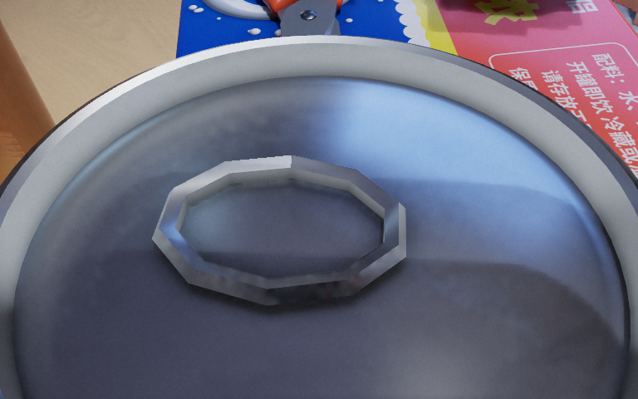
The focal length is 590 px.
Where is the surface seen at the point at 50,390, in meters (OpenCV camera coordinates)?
(-0.017, 0.012, 0.038)

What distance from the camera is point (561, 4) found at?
281 mm

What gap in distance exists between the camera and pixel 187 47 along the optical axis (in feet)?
0.900

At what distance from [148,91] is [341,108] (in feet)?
0.060

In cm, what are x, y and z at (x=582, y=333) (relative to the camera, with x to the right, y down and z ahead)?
(1.8, 0.9, 4.0)

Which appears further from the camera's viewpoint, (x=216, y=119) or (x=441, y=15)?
(x=441, y=15)

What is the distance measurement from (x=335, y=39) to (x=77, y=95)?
0.467 m

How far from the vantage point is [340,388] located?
0.120 ft

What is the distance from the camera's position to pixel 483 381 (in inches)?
1.46

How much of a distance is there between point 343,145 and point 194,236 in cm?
1.6

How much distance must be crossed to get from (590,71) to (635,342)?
0.780ft

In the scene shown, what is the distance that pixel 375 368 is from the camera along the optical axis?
37mm

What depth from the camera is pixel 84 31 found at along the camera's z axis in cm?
53.8

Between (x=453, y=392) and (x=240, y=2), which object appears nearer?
(x=453, y=392)

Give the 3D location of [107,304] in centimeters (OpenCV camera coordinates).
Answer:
(-1.5, 0.7, 4.1)

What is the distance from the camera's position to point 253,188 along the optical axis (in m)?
0.049

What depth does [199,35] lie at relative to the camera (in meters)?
0.280

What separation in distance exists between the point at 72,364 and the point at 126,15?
0.568m

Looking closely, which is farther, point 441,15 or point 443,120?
point 441,15

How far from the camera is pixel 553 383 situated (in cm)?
3.8
